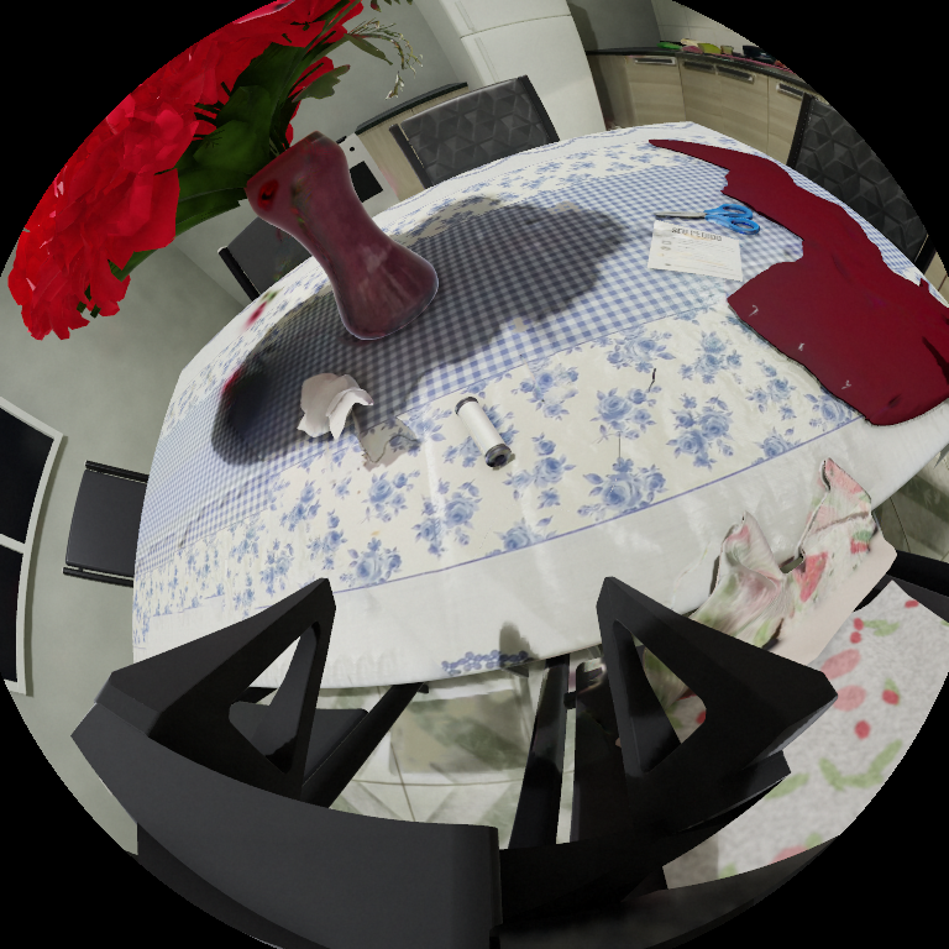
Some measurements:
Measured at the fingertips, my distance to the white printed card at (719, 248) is 42 centimetres.
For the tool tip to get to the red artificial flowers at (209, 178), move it 21 centimetres to the left, 24 centimetres up and 16 centimetres forward.
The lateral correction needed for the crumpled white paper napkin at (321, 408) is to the left.
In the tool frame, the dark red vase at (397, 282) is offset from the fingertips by 8 centimetres to the left, 13 centimetres up and 32 centimetres forward.
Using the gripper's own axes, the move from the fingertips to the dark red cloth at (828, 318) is 33 centimetres to the right, 13 centimetres up and 14 centimetres forward.
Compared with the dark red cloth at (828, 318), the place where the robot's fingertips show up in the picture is lower.
